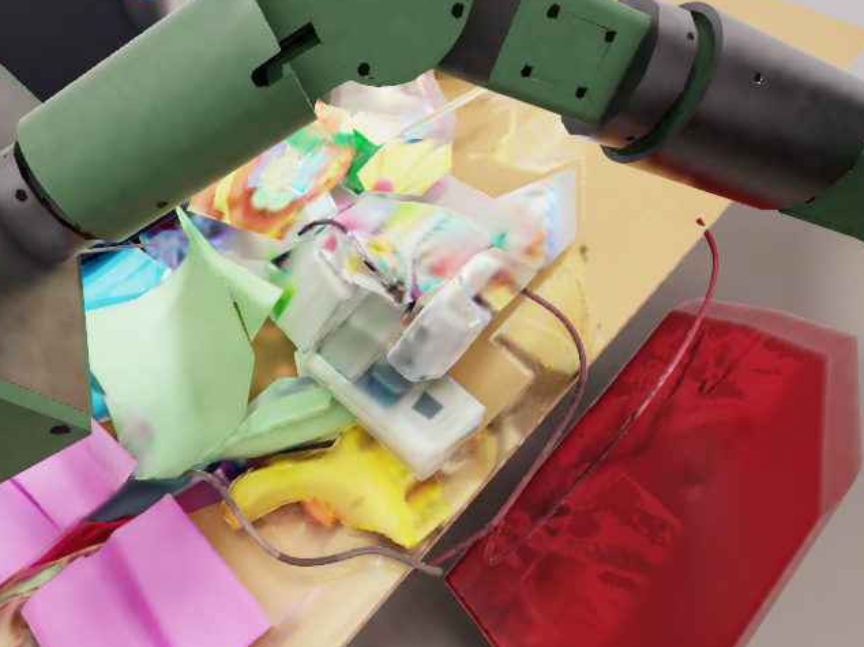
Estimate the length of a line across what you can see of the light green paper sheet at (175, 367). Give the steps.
Actual span ≈ 14.5 cm
Opposite edges: (107, 407), (268, 315)
Span in the image = √((268 − 107)² + (407 − 315)²) = 185 px
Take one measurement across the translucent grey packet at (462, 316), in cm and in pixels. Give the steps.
Actual span ≈ 4.1 cm
Opposite edges: (436, 292), (479, 332)
Span in the image = √((479 − 436)² + (332 − 292)²) = 59 px
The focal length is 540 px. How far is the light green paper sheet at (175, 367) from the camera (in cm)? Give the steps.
Distance = focal length × actual span / span in the image = 540 × 14.5 / 185 = 42.3 cm
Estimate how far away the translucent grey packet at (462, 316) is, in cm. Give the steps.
Distance = focal length × actual span / span in the image = 540 × 4.1 / 59 = 37.5 cm
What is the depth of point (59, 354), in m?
0.160
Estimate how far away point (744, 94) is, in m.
0.199
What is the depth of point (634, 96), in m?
0.196
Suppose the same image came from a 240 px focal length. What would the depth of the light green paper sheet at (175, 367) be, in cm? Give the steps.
Distance = focal length × actual span / span in the image = 240 × 14.5 / 185 = 18.8 cm
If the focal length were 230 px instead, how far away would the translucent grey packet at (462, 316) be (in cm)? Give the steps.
Distance = focal length × actual span / span in the image = 230 × 4.1 / 59 = 16.0 cm
